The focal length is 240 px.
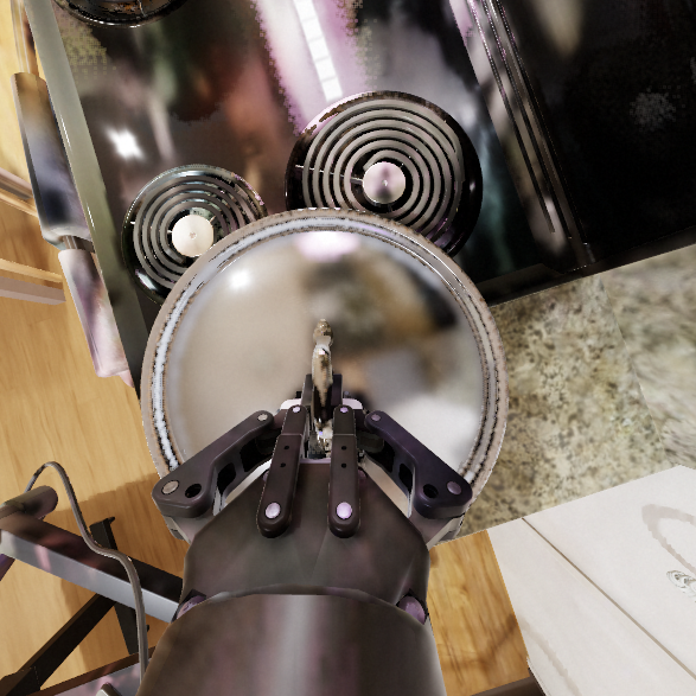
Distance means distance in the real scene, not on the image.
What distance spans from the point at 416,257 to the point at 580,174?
0.672 feet

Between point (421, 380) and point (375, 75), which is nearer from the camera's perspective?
point (421, 380)

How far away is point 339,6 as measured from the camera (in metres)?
0.29

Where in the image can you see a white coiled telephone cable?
(682,581)

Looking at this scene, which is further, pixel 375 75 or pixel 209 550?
pixel 375 75

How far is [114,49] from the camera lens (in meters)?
0.28

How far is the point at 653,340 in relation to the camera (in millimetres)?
320

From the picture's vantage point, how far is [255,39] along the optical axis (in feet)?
0.93

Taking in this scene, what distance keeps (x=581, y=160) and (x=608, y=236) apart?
8.3cm

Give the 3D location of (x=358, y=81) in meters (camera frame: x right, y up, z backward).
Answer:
(0.010, 0.324, -0.289)

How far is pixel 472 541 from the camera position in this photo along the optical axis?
3.984 ft

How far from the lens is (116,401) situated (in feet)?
3.78

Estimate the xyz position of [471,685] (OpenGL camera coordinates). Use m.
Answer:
(0.569, -1.592, -1.205)

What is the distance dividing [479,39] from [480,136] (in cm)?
11.3

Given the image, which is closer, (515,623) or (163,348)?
(163,348)

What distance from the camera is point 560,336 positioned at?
0.35 m

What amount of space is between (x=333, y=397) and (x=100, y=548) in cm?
23.3

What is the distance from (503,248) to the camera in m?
0.29
